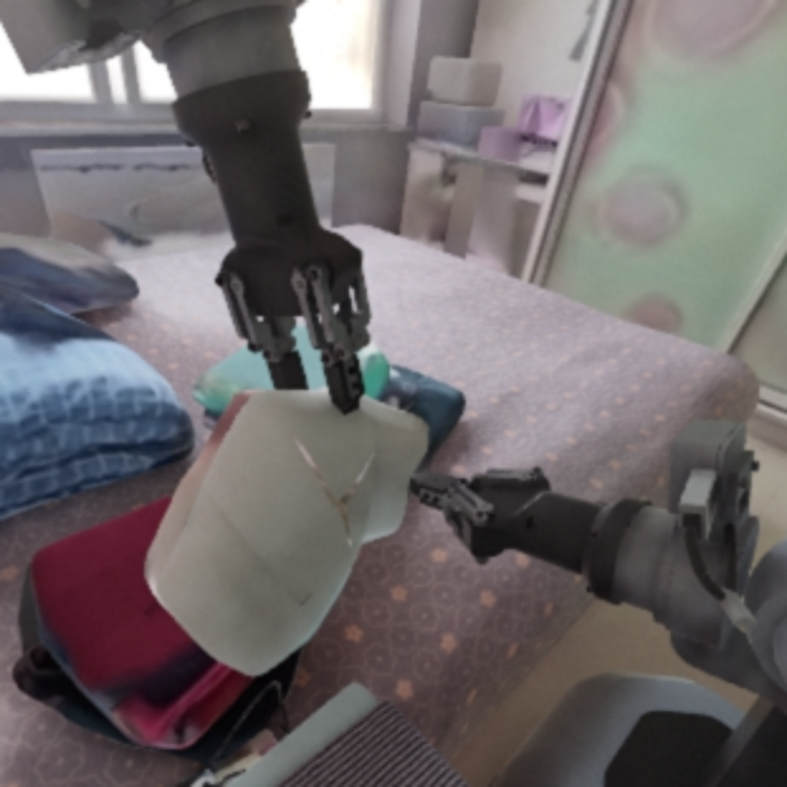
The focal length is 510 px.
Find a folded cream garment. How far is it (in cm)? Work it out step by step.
Location: (226, 527)
Edge pixels: (201, 647), (344, 415)
Apparent span = sqrt((344 - 201)^2 + (647 - 415)^2) = 273 px
Real span: about 17.5 cm
Distance = focal length * real span / apparent span = 510 * 17.5 / 273 = 32.7 cm
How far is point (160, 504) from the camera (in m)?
0.68
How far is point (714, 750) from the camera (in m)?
0.79
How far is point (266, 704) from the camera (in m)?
0.57
